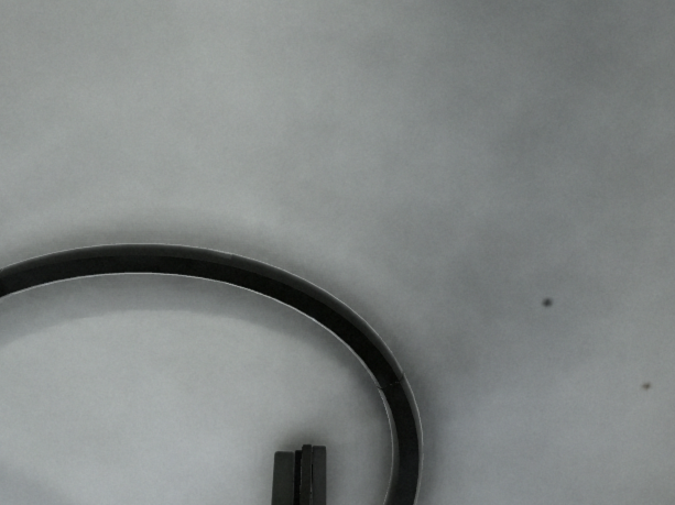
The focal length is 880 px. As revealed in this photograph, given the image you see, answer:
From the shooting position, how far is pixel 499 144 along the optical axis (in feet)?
0.49

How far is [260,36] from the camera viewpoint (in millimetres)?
140

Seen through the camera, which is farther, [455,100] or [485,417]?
[485,417]

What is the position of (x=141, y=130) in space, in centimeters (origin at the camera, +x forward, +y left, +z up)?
(14.5, 3.3, 2.0)

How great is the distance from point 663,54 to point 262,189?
0.225 ft

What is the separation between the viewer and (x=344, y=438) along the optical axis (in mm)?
169

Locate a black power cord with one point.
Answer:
(113, 264)

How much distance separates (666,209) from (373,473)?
0.07 meters

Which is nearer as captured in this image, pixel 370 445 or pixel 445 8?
pixel 445 8

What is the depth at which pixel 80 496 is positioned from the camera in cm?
17.3

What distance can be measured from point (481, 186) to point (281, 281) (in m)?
0.04

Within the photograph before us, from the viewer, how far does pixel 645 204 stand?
0.15 meters

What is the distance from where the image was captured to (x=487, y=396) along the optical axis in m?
0.17

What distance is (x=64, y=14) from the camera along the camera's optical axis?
0.14 m

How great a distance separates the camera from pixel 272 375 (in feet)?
0.54

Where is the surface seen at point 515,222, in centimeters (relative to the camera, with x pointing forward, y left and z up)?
(15.3, -3.1, 0.5)
